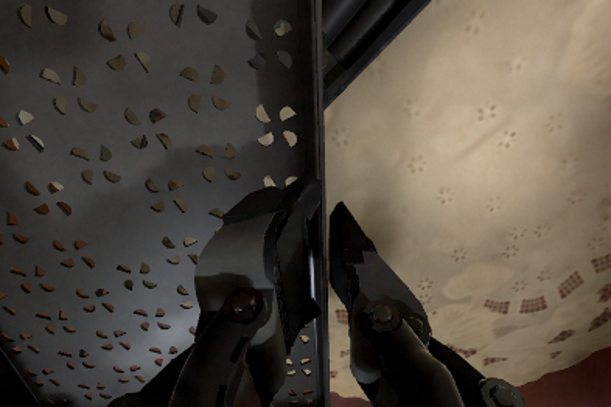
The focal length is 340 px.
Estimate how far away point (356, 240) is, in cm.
11.1
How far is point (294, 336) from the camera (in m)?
0.12
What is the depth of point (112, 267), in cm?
14.6
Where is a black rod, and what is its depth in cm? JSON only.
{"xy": [375, 13], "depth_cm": 14.2}
